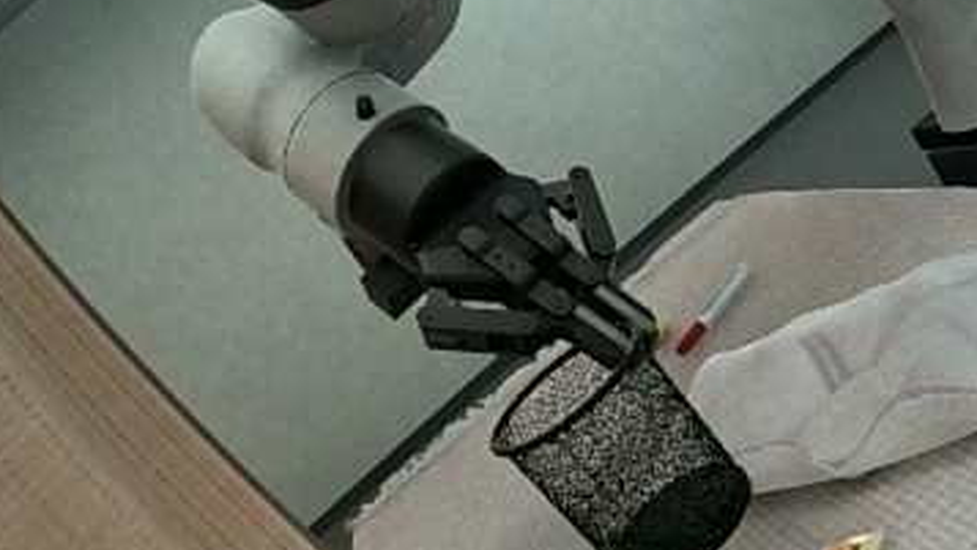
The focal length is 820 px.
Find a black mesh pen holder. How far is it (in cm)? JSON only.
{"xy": [691, 543], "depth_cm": 38.1}
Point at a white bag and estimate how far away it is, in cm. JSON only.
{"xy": [855, 425], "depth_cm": 45.8}
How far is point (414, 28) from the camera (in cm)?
44.7
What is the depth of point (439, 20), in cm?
45.8
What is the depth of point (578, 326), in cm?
39.1
